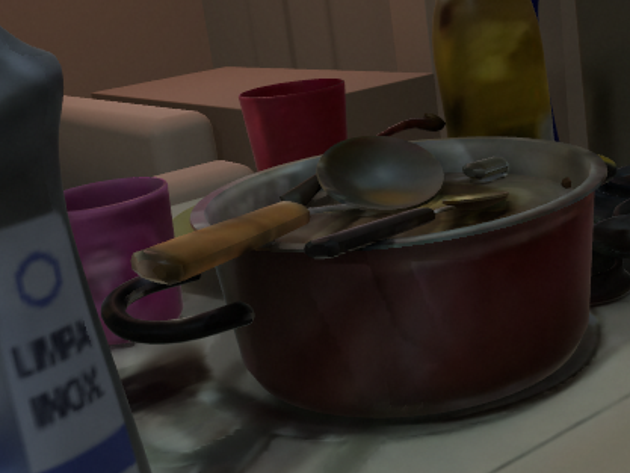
Does the spoon at 367,234 or the utensil at 428,120 sit farther from the camera?
the utensil
Does the ladle at 404,168 or the point at 17,330 sit farther from the camera?
the ladle at 404,168
Does the point at 179,307 or the point at 9,91 sit farther from the camera?
the point at 179,307
Does the point at 68,231 or the point at 98,183 sit farther from the camera?
the point at 98,183
Does the point at 402,354 or the point at 37,470 sit farther from the camera?
the point at 402,354
how far the spoon at 367,234 from the utensil at 428,120
27.8 cm
How far do you reckon the ladle at 404,168 is from the point at 179,307?
17.7 cm
